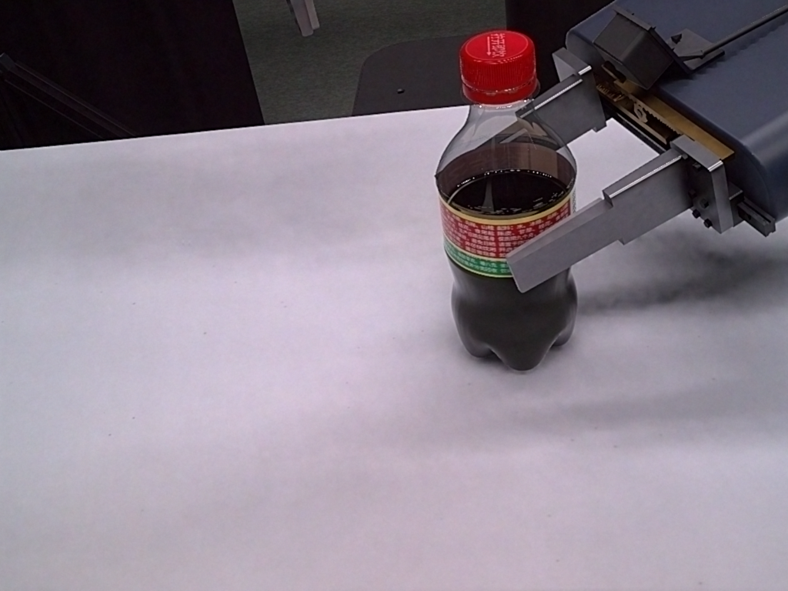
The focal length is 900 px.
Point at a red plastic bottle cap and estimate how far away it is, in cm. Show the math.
Pixel: (489, 58)
Endpoints: (460, 61), (535, 61)
Apparent size = 535 - 460 = 75 px
True size ~ 3.0 cm
Depth = focal length * true size / apparent size = 900 * 3.0 / 75 = 36.0 cm
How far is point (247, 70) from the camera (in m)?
1.780
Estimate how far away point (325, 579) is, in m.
0.371
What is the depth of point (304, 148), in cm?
63.2
